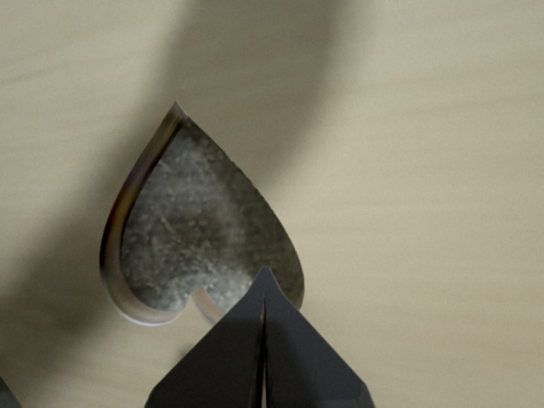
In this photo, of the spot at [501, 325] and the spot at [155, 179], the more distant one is the spot at [155, 179].
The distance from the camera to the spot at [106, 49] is 11.0cm.
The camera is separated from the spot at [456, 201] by 7.8cm.
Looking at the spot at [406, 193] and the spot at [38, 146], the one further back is the spot at [38, 146].
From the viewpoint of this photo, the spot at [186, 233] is 16.2cm away.
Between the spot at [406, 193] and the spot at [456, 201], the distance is 1.9cm.
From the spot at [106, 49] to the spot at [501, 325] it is 24.3cm.
